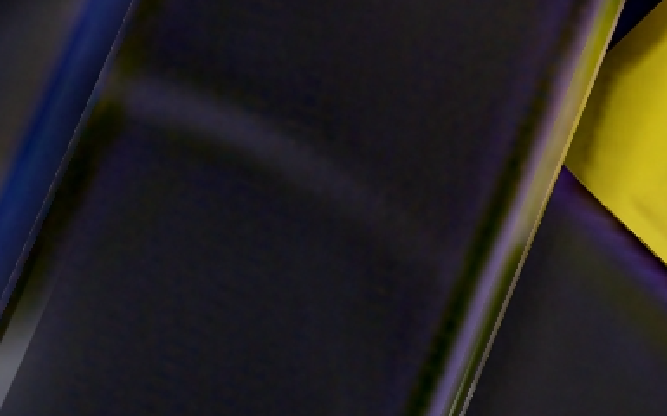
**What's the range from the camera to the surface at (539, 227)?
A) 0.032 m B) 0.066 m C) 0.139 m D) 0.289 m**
D

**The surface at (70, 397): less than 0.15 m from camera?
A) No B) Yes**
A

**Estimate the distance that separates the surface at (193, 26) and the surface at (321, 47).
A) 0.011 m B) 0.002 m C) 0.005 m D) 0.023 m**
D

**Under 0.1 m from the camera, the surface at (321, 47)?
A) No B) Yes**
A

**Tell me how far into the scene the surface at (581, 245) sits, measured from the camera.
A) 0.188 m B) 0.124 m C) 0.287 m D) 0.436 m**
C

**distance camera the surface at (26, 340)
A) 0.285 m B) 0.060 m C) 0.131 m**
A

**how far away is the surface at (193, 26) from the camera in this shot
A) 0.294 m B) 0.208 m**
A

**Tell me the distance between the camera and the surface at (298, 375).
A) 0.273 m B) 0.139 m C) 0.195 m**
A

